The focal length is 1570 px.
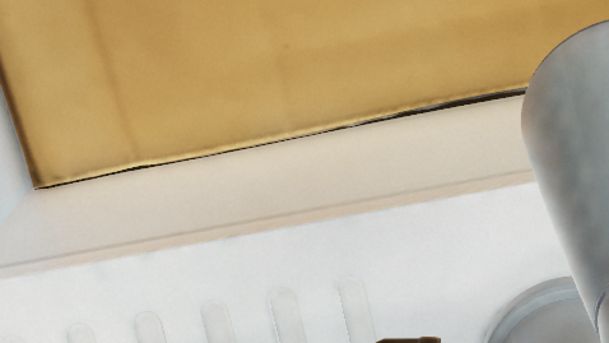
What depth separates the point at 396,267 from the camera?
0.407 meters

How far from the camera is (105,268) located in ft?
1.357

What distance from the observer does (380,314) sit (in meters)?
0.411

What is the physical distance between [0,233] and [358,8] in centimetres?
12.6

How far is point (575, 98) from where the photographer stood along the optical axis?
24.6 cm

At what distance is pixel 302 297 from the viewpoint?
412 millimetres

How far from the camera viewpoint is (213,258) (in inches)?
16.16

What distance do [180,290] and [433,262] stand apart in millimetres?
67

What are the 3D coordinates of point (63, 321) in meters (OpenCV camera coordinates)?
(-0.063, 0.040, 0.419)

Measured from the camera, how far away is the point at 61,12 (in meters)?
0.486

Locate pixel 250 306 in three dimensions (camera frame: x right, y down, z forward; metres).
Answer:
(-0.014, 0.035, 0.413)

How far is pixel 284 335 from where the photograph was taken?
0.416m

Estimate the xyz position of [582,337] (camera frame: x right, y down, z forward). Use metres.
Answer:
(0.067, 0.040, 0.375)

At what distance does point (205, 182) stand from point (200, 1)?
0.056m

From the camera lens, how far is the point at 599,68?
246 mm
